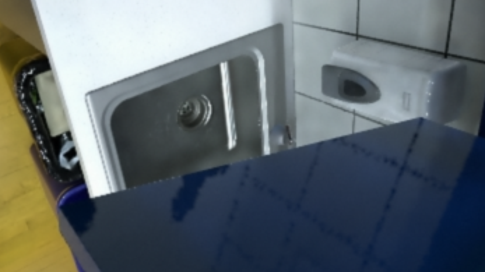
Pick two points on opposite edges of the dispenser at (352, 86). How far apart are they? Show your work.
Actual size ≈ 13.5 cm
Edge pixels: (321, 76), (380, 96)
Apparent size = sqrt((380 - 321)^2 + (96 - 76)^2) = 62 px
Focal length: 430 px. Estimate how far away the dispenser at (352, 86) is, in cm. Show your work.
Depth = focal length * actual size / apparent size = 430 * 13.5 / 62 = 93.6 cm
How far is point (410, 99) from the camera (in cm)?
83.0
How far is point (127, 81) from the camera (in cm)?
92.5
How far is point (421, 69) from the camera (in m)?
0.811
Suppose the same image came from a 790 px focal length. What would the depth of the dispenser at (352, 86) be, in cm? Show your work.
Depth = focal length * actual size / apparent size = 790 * 13.5 / 62 = 172.0 cm
